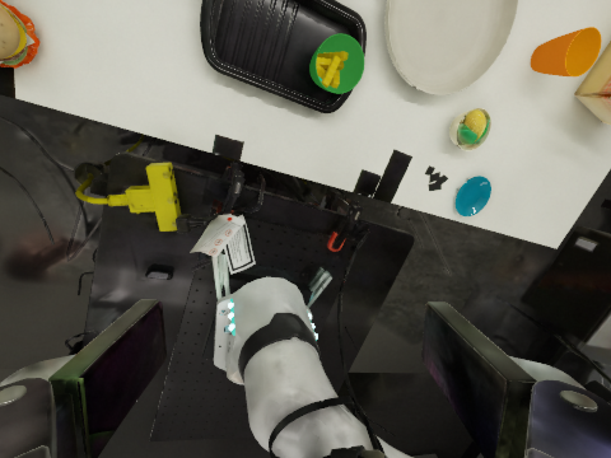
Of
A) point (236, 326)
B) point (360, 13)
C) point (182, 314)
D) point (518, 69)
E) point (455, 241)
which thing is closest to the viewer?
point (236, 326)

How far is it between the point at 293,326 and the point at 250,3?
19.08 inches

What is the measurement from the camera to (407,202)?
66.7 cm

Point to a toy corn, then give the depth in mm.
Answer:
[474, 134], 582 mm

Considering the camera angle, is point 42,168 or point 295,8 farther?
point 42,168

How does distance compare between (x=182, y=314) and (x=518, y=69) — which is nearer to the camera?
(x=182, y=314)

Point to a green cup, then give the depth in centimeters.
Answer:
(350, 73), 47.4 centimeters

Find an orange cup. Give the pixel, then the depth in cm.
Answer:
[579, 46], 57.3 cm

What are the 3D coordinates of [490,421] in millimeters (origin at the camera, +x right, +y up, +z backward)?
(40, -41, -64)

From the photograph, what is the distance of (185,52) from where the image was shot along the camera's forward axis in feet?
1.44

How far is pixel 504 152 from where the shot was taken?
686 mm

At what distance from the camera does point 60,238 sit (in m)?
1.19

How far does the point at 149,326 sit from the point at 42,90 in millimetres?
515

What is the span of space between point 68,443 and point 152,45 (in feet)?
1.69

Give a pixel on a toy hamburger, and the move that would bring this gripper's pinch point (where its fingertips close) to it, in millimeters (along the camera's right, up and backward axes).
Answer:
[10, 34], offset (-347, 263, -230)

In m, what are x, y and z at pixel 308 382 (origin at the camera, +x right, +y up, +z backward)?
(0.003, -0.182, -0.349)

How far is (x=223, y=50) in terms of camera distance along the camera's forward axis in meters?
0.45

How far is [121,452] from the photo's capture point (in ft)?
2.19

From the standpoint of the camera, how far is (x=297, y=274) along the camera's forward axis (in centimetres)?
59.8

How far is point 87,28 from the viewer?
397 millimetres

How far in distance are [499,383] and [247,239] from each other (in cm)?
46.9
